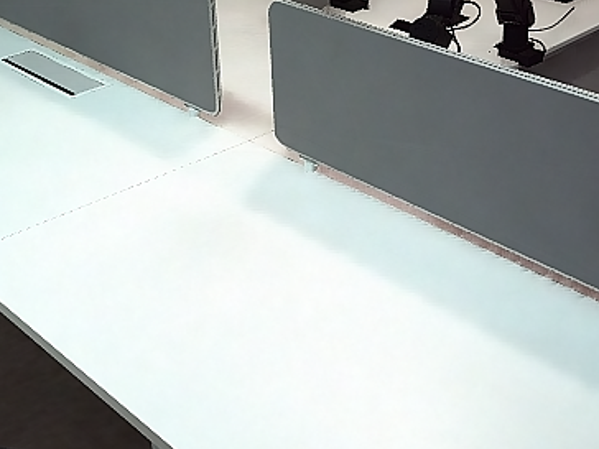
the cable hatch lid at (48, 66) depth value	9.1 feet.
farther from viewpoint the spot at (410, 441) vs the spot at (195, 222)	The spot at (195, 222).
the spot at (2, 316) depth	10.3 feet.
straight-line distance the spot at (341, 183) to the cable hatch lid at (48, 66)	3.4 feet.
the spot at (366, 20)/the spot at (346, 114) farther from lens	The spot at (366, 20).
